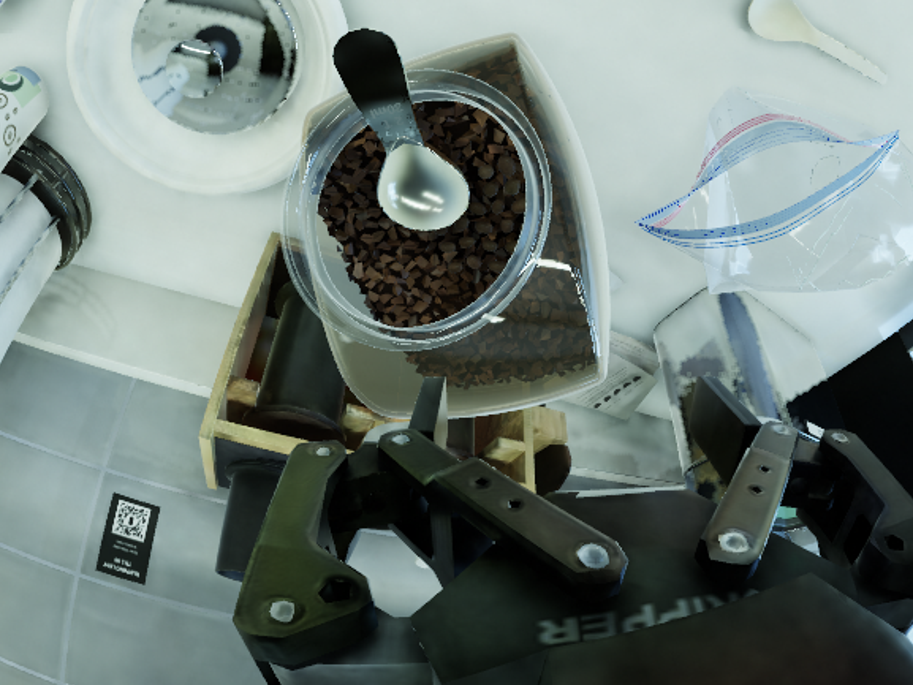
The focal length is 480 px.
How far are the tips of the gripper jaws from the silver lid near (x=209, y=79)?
Estimated at 10.9 inches.
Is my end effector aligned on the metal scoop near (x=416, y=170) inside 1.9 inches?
Nope
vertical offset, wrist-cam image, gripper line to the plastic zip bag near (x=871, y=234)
A correction of 2.4 inches up.
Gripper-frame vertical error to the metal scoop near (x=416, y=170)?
The gripper should go 3.0 inches up.
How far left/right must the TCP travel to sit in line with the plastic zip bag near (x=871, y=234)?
It comes to 10.3 inches to the right.
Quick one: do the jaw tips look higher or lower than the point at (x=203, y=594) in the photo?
In the photo, the jaw tips appear higher than the point at (x=203, y=594).
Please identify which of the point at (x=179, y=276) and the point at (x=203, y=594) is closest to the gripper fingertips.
It would be the point at (x=203, y=594).
